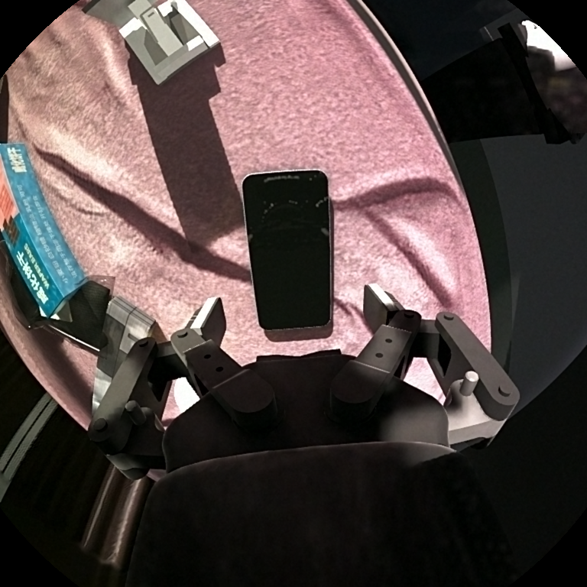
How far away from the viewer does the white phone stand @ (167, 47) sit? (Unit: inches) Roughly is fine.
5 inches.

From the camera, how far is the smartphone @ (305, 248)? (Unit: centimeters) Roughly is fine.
21 centimeters.

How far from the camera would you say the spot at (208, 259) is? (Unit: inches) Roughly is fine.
9 inches.

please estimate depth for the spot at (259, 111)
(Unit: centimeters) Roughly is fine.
17 centimeters.

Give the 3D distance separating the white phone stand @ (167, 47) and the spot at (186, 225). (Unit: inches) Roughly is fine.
7 inches.

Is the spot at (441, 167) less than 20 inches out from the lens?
Yep.

